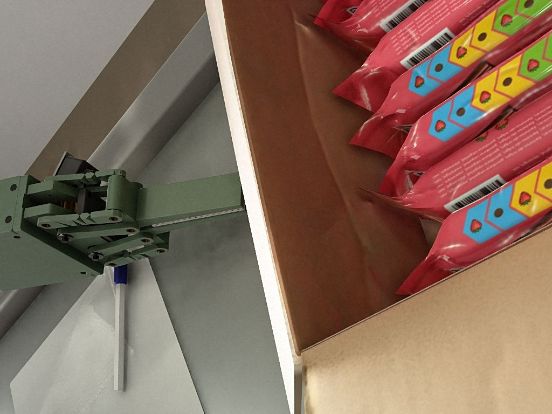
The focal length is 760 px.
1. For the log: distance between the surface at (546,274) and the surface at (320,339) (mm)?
Best guess: 105mm.
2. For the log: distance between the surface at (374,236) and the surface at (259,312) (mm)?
Best guess: 142mm.
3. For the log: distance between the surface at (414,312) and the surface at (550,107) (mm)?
Best guess: 129mm.
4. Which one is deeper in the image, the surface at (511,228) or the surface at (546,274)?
Looks like the surface at (511,228).
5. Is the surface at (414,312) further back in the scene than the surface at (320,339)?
no
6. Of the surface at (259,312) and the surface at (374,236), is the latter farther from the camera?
no
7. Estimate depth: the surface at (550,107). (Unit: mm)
Depth: 329mm.
